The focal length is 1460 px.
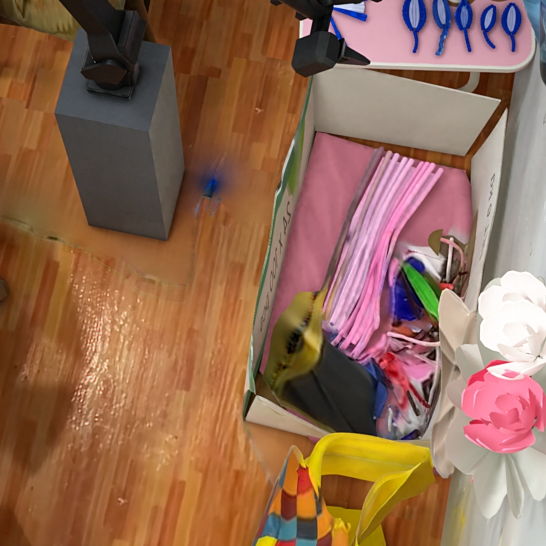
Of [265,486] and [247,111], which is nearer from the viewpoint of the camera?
[265,486]

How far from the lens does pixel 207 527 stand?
7.864ft

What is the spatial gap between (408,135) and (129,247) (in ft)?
1.726

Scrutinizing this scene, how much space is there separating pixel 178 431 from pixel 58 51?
74.0 cm

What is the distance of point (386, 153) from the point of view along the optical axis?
257.2cm

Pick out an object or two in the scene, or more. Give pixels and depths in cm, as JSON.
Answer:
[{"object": "white cardboard box", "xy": [418, 121], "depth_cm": 252.0}, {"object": "black packaging", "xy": [340, 382], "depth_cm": 239.5}, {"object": "blue petal", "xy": [420, 9], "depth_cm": 237.7}, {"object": "multicoloured checked bag", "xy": [297, 498], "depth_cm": 222.4}, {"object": "pink fuzzy strips", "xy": [355, 278], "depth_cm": 248.8}]

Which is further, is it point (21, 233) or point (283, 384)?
point (21, 233)

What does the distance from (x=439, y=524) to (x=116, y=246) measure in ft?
2.389

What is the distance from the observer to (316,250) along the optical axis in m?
2.511

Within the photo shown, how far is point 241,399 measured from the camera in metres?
2.465

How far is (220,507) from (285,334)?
0.309 m

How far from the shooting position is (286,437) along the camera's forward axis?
2446 millimetres

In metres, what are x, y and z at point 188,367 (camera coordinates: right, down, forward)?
(-0.143, 0.160, 2.482)

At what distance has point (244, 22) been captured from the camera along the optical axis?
2.689 meters

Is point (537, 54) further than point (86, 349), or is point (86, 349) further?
point (86, 349)

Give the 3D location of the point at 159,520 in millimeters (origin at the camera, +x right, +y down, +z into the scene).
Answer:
(-186, 406, 2399)

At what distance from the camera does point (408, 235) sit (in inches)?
100.14

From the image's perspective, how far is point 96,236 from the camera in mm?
2554
